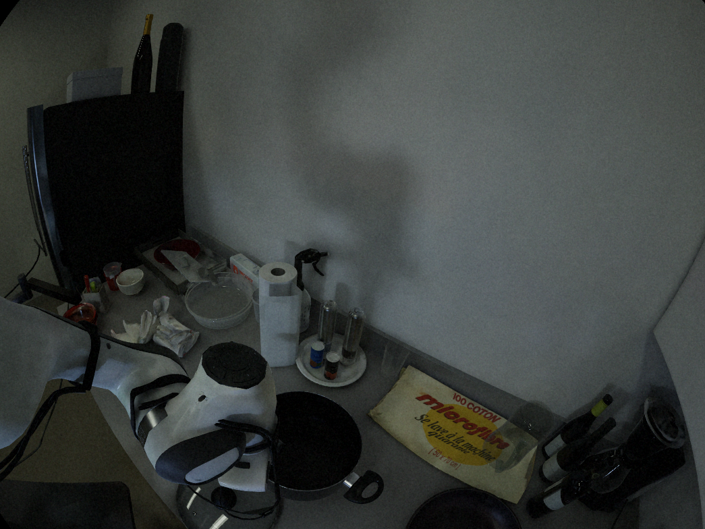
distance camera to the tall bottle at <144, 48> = 81.3 cm
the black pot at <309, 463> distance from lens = 56.6 cm
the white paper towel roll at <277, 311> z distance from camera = 77.2 cm
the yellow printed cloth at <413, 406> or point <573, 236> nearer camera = Point <573, 236>
